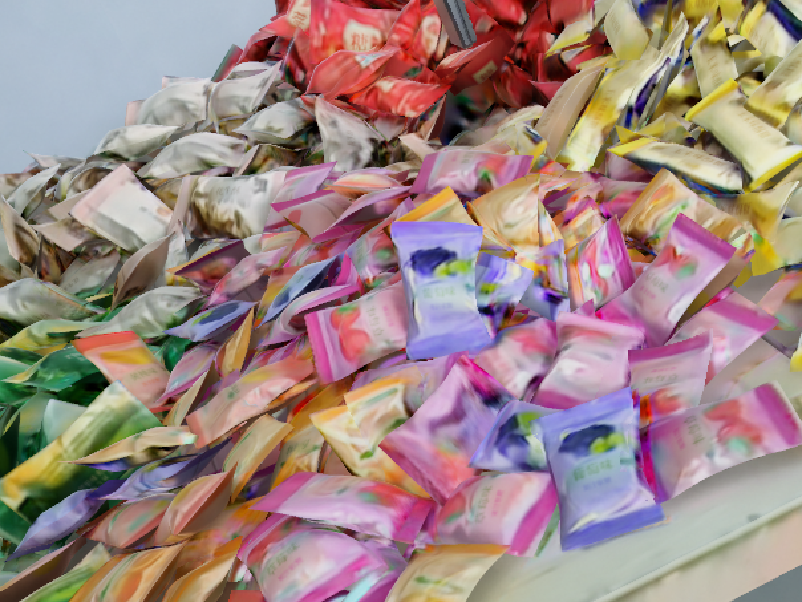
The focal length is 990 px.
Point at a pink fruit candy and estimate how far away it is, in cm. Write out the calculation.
Location: (695, 257)
Edge pixels: (631, 326), (706, 230)
Size in the image = √((706 − 631)² + (326 − 230)²) = 122 px
Physical size ≈ 4.9 cm
Depth = focal length × physical size ÷ size in the image = 990 × 4.9 ÷ 122 = 39.8 cm
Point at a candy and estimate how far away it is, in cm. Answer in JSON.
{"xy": [125, 589], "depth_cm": 36.1}
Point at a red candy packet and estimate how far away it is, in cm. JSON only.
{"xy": [495, 55], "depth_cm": 64.5}
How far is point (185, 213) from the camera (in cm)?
61.3
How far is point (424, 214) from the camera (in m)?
0.446
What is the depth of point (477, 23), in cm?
68.9
